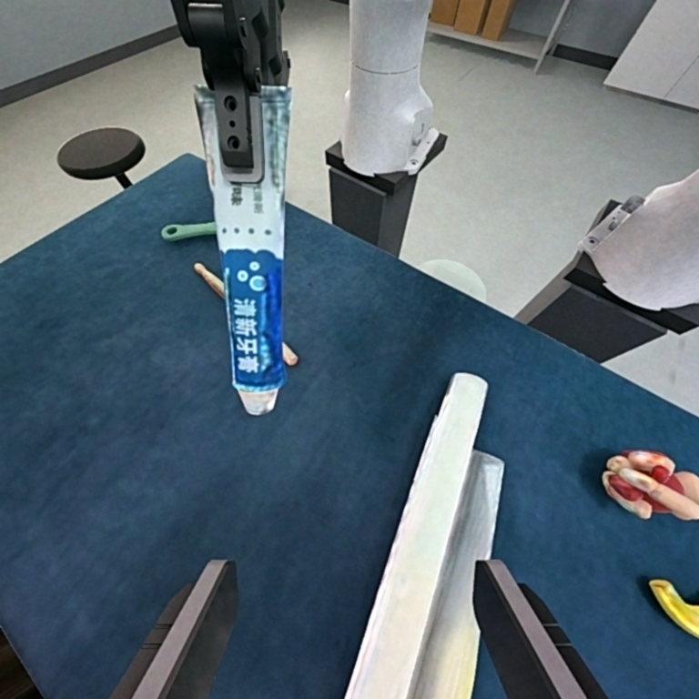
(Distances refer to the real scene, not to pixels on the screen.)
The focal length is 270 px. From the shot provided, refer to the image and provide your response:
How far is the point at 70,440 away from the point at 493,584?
0.449m

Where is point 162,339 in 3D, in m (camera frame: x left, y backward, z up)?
(0.266, -0.380, 0.015)

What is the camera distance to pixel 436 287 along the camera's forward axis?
1.386 ft

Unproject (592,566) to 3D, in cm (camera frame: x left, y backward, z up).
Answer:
(-24.5, -27.0, -21.9)

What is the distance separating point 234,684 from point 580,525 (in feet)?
1.199

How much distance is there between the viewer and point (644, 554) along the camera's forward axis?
27.5 cm

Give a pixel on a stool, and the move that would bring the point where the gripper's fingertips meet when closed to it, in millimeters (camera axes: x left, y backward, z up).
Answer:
[98, 159], offset (967, -941, 805)

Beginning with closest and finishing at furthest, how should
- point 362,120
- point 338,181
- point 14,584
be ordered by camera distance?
point 14,584, point 362,120, point 338,181

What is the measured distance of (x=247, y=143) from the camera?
0.133 meters

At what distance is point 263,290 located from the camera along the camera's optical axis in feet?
0.521

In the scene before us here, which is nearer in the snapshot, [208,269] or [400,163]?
[208,269]

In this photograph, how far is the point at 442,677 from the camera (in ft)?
0.712

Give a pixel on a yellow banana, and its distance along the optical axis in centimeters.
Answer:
(692, 622), 23.4 centimeters

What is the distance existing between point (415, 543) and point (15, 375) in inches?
21.10

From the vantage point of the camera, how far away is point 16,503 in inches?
11.47

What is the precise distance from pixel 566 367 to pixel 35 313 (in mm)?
766

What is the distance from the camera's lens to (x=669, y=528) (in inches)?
11.20

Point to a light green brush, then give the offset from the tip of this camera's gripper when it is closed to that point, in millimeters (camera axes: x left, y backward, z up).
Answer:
(167, 235), offset (302, -351, 263)

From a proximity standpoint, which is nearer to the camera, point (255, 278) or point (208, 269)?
point (255, 278)

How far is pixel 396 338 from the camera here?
382 millimetres
